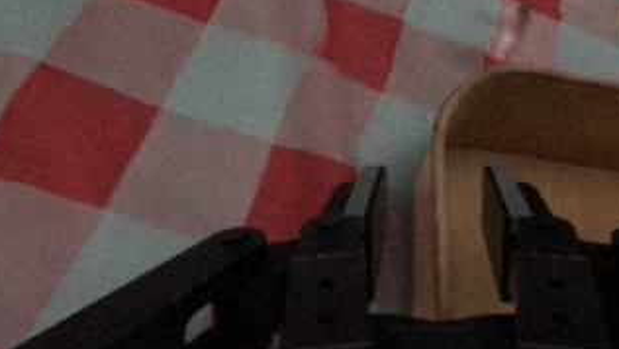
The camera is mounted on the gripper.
The spot at [91, 10] vs the spot at [138, 302]: is the first one farther from the camera?
A. No B. Yes
B

Depth estimate for the spot at [36, 75], please.
A. 55.9 cm B. 19.4 cm C. 32.9 cm D. 94.8 cm
B

how much further back is the spot at [578, 42] compared to the spot at [77, 238]
A. 2.9 cm B. 13.0 cm C. 6.2 cm D. 1.4 cm
C

When you look at this picture and think about how far things are from the camera, which would you say is nearer, the spot at [275, 187] or the spot at [298, 324]?
A. the spot at [275, 187] B. the spot at [298, 324]
B

